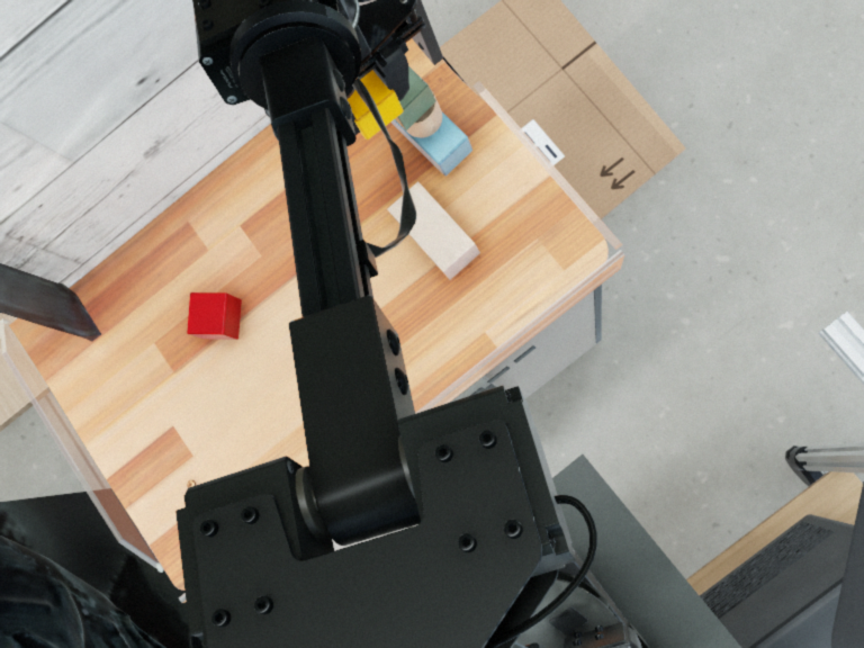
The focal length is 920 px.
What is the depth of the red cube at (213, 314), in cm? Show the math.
Physical size ≈ 3.8 cm
Edges: (189, 313), (240, 317)
Size in the image = √((240 - 189)² + (317 - 313)²) = 51 px
Depth = focal length × physical size / size in the image = 920 × 3.8 / 51 = 68.5 cm
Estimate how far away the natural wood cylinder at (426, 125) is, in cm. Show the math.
Physical size ≈ 2.6 cm
Edges: (415, 137), (440, 111)
Size in the image = √((440 - 415)² + (137 - 111)²) = 36 px
Depth = focal length × physical size / size in the image = 920 × 2.6 / 36 = 66.4 cm
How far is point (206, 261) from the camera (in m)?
0.70
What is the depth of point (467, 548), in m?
0.23
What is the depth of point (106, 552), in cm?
97.7
